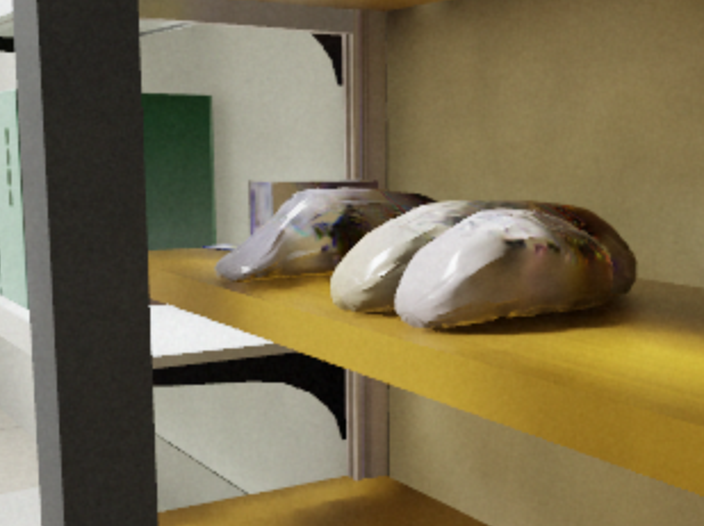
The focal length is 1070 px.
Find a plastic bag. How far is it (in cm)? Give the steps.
Position in the image: (520, 283)
Opposite edges: (493, 209), (507, 316)
Size in the image = √((507 - 493)² + (316 - 209)²) = 108 px
Physical size ≈ 7.0 cm
Distance from the camera = focal length · physical size / size in the image = 1070 · 7.0 / 108 = 69.4 cm
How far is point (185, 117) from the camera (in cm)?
149.6
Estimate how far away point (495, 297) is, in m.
0.633
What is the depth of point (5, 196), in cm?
145.7
